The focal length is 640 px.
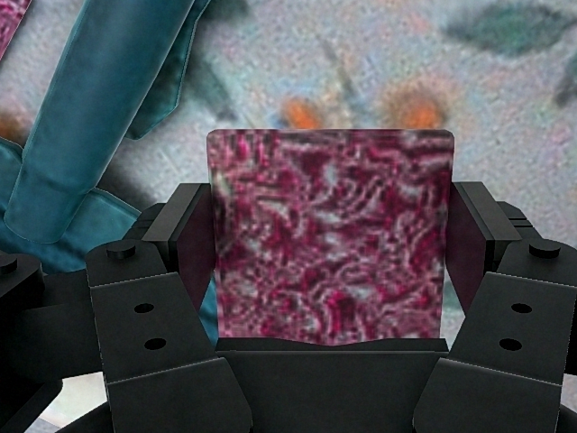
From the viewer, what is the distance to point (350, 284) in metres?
0.159

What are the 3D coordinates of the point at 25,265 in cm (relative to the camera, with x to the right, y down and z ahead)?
(-4.3, 0.8, 10.7)

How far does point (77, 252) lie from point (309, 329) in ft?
0.314

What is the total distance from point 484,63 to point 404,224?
8.7 centimetres

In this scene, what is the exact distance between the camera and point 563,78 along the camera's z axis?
21.1 centimetres

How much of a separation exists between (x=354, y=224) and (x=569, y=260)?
0.191 ft

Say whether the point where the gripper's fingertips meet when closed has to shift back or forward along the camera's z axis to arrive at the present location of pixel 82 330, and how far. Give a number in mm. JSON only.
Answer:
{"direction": "back", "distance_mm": 44}

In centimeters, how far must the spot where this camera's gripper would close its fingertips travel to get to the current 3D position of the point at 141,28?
7.7

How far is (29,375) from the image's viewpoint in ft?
0.354

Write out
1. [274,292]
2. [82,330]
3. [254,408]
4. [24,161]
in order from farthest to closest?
[24,161] > [274,292] > [82,330] > [254,408]

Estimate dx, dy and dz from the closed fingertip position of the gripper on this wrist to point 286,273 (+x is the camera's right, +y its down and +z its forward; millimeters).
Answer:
(-10, 12, 7)

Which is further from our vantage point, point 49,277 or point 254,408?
point 49,277

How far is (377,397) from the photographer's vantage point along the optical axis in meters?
0.074

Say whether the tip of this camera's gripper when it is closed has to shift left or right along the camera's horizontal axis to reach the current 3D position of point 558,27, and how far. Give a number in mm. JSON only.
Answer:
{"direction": "right", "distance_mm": 78}

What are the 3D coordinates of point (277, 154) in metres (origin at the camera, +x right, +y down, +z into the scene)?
(-0.003, -0.014, 0.148)

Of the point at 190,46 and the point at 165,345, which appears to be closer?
the point at 165,345

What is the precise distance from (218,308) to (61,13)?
11.7 centimetres

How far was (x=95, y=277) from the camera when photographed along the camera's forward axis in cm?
10.3

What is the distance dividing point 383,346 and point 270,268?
0.248 feet

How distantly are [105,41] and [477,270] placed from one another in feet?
0.384

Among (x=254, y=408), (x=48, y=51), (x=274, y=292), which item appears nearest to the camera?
(x=254, y=408)

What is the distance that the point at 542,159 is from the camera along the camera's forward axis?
0.728 ft

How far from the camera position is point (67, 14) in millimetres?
213

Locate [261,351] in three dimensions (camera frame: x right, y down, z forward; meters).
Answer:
(-0.003, 0.018, 0.084)

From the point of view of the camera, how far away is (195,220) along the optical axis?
0.134 m

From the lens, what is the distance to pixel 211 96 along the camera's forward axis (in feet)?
0.722

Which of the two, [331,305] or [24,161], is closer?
[331,305]
